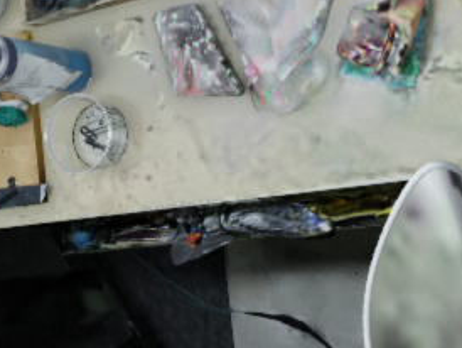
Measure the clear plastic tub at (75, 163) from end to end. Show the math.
True span ≈ 12.2 cm
Endpoints: (47, 119), (123, 155)
Apparent span = √((123 − 47)² + (155 − 119)²) = 84 px
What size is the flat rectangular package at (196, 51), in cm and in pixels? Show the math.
True span ≈ 13.7 cm
Endpoints: (181, 5), (211, 96)
Apparent span = √((211 − 181)² + (96 − 5)²) = 96 px
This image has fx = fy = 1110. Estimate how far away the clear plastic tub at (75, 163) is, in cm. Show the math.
Distance = focal length × true span ÷ apparent span = 1110 × 12.2 ÷ 84 = 161.2 cm
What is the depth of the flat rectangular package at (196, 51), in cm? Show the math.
Distance = focal length × true span ÷ apparent span = 1110 × 13.7 ÷ 96 = 158.4 cm
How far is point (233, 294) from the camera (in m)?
2.52
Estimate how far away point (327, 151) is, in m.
1.45
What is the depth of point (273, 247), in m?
2.48
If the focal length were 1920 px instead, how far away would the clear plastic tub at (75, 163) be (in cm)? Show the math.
Distance = focal length × true span ÷ apparent span = 1920 × 12.2 ÷ 84 = 278.9 cm
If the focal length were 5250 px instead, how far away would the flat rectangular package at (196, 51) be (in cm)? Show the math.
Distance = focal length × true span ÷ apparent span = 5250 × 13.7 ÷ 96 = 749.2 cm
